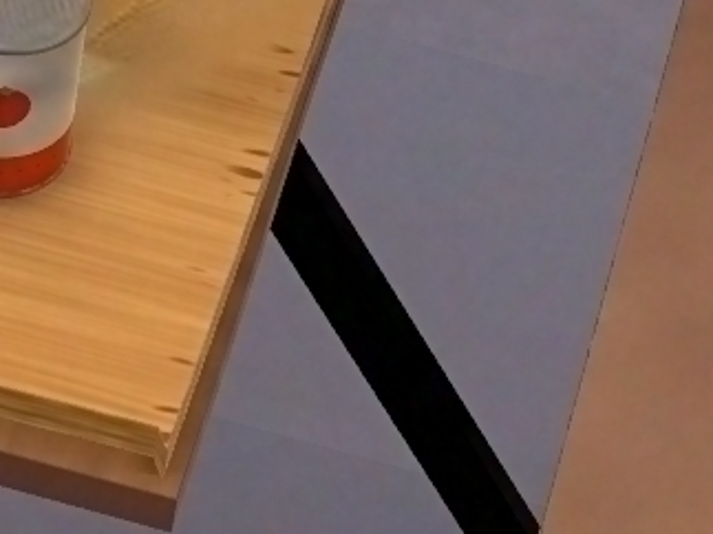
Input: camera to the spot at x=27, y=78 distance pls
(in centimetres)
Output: 119
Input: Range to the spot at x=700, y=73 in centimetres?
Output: 134
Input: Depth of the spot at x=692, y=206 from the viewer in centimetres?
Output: 130
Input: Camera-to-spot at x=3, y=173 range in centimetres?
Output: 122
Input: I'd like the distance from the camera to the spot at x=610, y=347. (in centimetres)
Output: 125
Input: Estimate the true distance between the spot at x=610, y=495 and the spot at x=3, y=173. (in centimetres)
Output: 19
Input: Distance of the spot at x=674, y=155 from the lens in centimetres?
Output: 131
